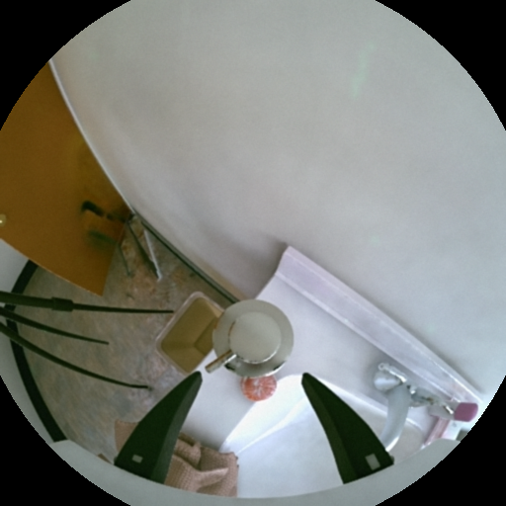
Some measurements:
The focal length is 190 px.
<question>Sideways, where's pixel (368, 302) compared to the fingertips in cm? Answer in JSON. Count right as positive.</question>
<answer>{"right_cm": 15.5}</answer>
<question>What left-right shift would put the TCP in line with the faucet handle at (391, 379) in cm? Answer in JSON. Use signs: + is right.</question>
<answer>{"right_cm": 19.4}</answer>
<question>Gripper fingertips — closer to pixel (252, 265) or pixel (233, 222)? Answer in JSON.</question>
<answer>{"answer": "pixel (233, 222)"}</answer>
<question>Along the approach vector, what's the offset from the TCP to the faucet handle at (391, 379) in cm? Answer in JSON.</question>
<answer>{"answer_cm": 4.8}</answer>
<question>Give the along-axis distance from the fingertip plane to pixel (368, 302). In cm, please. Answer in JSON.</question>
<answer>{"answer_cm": 9.9}</answer>
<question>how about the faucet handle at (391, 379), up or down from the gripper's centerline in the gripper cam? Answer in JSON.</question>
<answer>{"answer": "down"}</answer>
